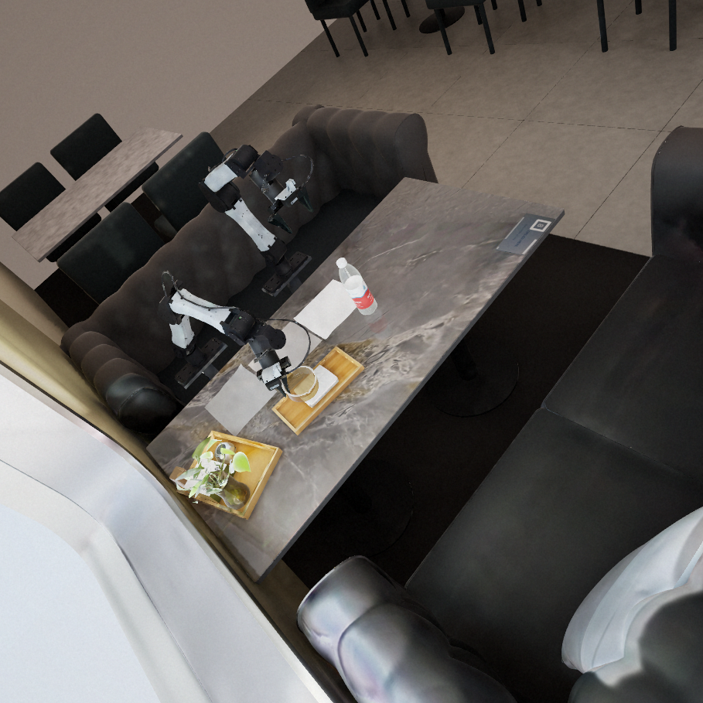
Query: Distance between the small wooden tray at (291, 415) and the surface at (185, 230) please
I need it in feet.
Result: 4.3 feet
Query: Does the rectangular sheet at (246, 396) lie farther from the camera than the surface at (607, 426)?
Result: Yes
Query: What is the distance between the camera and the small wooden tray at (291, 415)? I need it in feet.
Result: 5.5 feet
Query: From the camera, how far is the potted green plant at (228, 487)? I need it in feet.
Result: 4.9 feet
